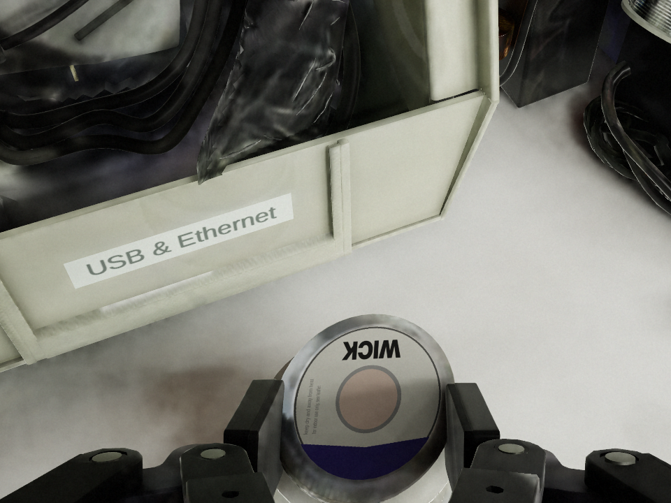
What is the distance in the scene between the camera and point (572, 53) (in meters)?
0.36

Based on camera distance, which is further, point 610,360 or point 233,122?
point 610,360

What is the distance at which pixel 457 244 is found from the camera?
322 millimetres

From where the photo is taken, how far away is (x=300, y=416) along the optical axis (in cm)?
18.8

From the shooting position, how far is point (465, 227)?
1.073 ft

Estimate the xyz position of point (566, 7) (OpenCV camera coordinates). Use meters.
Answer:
(0.096, -0.102, 0.332)

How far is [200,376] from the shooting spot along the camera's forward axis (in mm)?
288

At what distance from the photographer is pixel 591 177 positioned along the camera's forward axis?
343 millimetres

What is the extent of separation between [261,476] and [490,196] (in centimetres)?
23.0

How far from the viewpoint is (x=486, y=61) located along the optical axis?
0.780 feet

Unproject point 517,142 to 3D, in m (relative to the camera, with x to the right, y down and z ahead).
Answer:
(0.081, -0.048, 0.356)

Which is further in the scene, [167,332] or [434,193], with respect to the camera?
[167,332]

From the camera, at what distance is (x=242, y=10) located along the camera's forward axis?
0.861 ft

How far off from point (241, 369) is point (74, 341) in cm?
6.3

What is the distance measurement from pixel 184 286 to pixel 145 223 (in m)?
0.03

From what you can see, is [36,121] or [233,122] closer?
[233,122]

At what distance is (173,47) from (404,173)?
0.10 m
